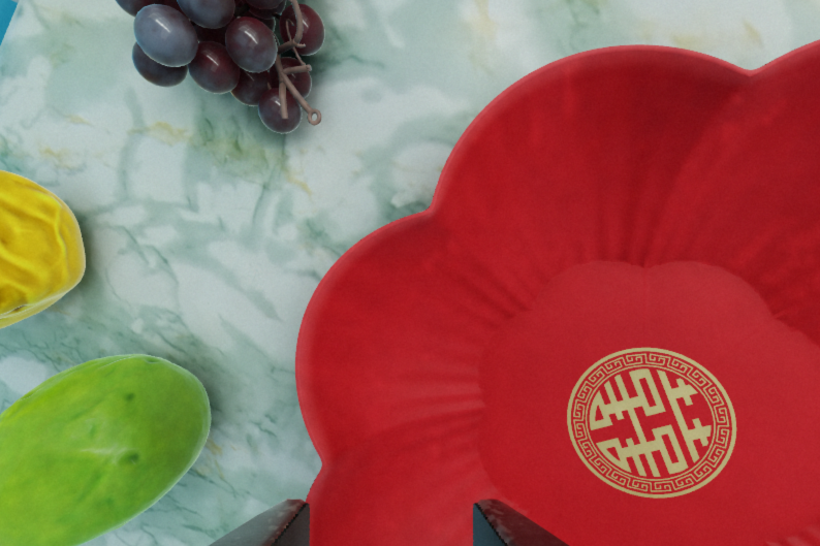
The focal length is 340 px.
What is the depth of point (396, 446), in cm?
13.1
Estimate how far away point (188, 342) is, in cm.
17.4
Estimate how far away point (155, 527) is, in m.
0.18
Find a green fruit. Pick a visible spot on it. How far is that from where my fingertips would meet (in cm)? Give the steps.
Where the fingertips would meet: pixel (391, 530), depth ≈ 6.3 cm
Green fruit: pixel (73, 427), depth ≈ 11.5 cm
Forward = object depth - fingertip depth = 11.5 - 6.3 = 5.2 cm
Right of the fingertips ≈ -10.8 cm
Down from the fingertips ≈ 0.9 cm
Straight-line distance = sqrt(forward^2 + right^2 + down^2) = sqrt(5.2^2 + (-10.8)^2 + 0.9^2) = 12.0 cm
